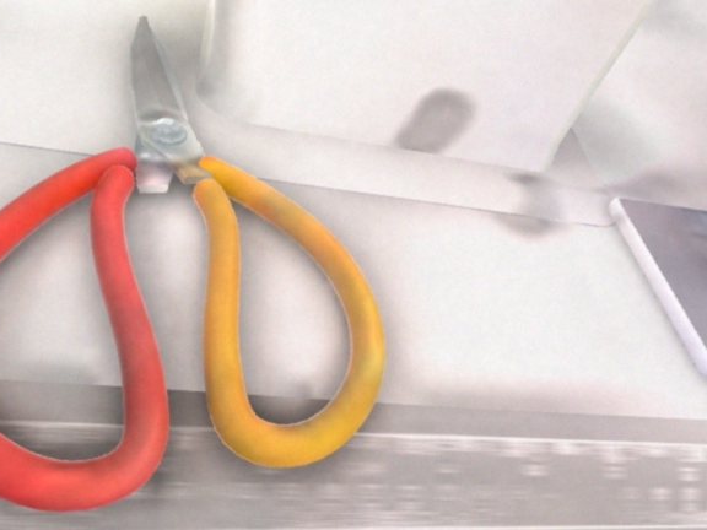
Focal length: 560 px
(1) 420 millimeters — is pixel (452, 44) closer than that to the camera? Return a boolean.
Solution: true
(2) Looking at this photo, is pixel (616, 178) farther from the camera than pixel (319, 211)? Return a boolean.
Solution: true
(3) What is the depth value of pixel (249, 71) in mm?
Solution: 204 millimeters
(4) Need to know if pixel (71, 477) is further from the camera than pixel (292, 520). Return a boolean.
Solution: false
